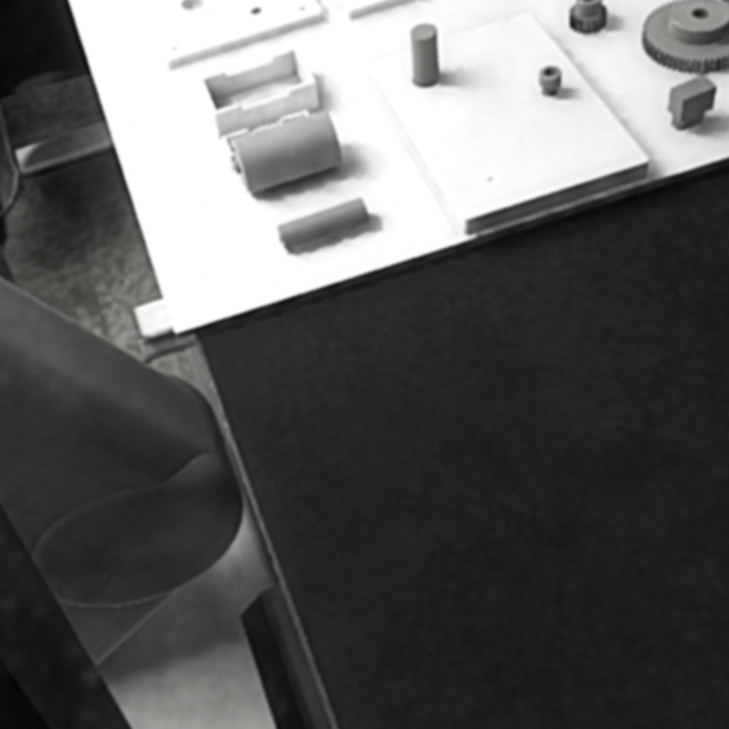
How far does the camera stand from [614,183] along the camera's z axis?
0.673m

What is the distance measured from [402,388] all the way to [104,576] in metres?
0.464

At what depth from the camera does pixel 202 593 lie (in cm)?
117.7

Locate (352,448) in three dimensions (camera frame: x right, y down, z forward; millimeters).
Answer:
(-7, 41, 596)

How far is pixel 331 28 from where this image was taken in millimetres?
791

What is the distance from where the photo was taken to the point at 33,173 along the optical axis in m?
1.866

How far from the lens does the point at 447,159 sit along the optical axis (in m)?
0.684

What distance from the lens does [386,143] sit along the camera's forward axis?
0.717 m

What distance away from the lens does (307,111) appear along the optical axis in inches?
29.20

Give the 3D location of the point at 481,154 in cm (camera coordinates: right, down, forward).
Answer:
(6.4, -11.9, 68.4)

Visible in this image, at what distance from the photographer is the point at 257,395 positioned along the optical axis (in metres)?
0.620

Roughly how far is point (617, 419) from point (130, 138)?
34.8 cm

